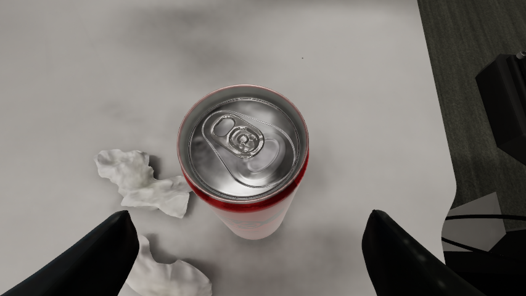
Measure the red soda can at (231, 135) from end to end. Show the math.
Actual size ≈ 5.8 cm
Edge pixels: (197, 101), (293, 197)
Size in pixels = √((293 − 197)² + (197 − 101)²) = 136 px
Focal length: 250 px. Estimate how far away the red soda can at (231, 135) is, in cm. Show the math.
Depth = focal length × actual size ÷ size in pixels = 250 × 5.8 ÷ 136 = 10.7 cm
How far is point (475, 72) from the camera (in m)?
1.24
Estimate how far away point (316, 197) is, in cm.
24.0
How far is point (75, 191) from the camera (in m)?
0.24
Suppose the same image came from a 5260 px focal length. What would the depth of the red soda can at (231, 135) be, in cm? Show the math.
Depth = focal length × actual size ÷ size in pixels = 5260 × 5.8 ÷ 136 = 224.3 cm
